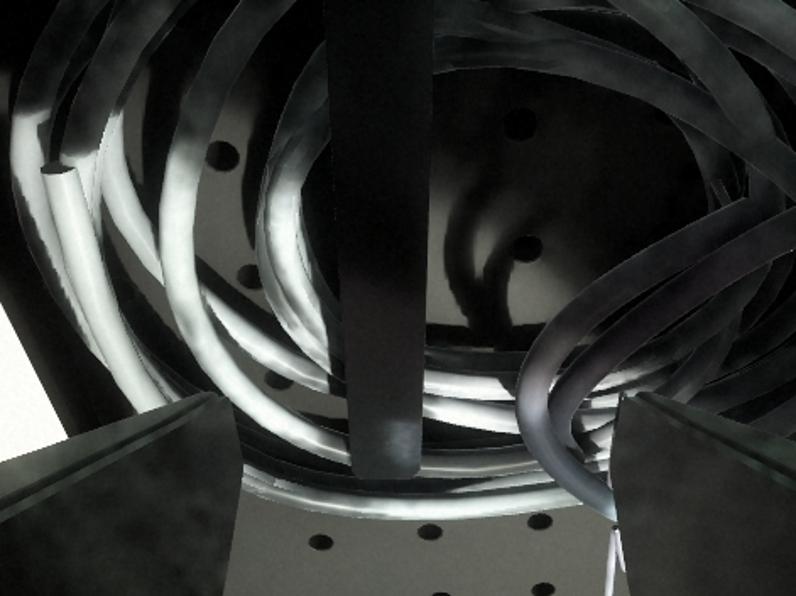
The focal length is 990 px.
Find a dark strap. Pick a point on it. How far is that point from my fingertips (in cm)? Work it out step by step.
Where the fingertips would meet: pixel (426, 426), depth ≈ 9.9 cm
Dark strap: pixel (374, 162), depth ≈ 12.7 cm
Ahead = object depth - fingertip depth = 12.7 - 9.9 = 2.8 cm
Right of the fingertips ≈ -0.7 cm
Down from the fingertips ≈ -3.0 cm
Distance = sqrt(ahead^2 + right^2 + down^2) = sqrt(2.8^2 + (-0.7)^2 + (-3.0)^2) = 4.2 cm
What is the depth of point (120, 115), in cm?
15.3
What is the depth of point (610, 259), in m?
0.18
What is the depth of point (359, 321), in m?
0.15
